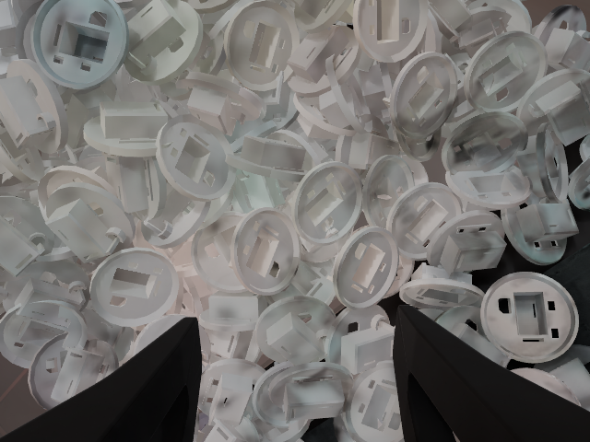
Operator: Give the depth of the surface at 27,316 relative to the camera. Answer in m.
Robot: 0.202 meters
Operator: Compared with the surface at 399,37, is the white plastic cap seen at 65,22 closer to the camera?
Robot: Yes
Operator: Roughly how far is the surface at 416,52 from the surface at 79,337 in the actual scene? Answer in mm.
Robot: 181 millimeters
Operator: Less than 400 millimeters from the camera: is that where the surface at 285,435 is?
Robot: Yes
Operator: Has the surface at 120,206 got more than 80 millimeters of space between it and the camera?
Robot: Yes
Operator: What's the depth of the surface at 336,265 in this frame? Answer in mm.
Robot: 189 millimeters
